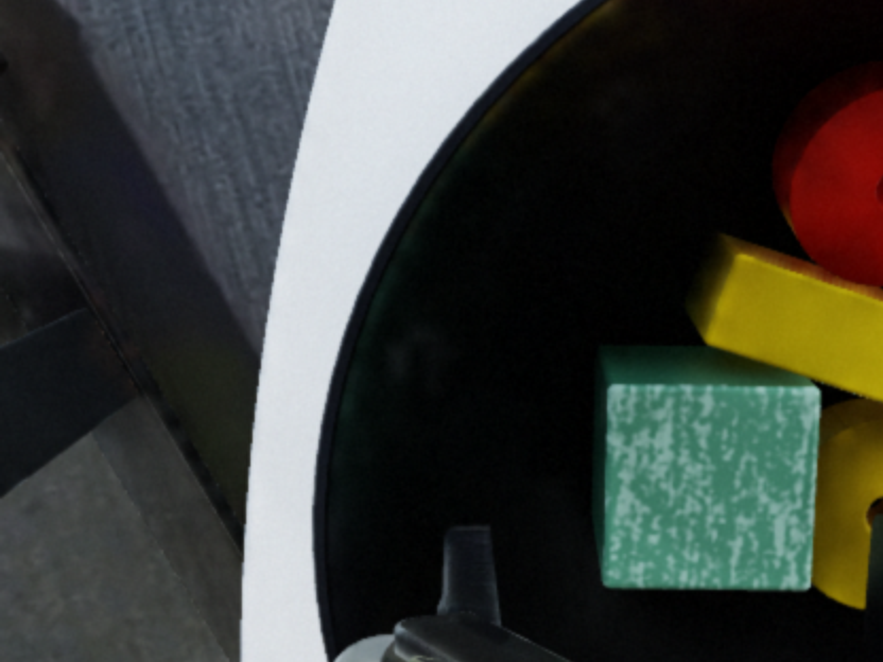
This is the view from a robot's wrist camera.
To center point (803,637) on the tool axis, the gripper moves 0.032 m to the right and 0.031 m down.
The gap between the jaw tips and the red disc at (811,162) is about 0.066 m.
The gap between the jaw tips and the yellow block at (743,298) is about 0.042 m.
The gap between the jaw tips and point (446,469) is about 0.040 m.
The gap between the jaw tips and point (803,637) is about 0.056 m.
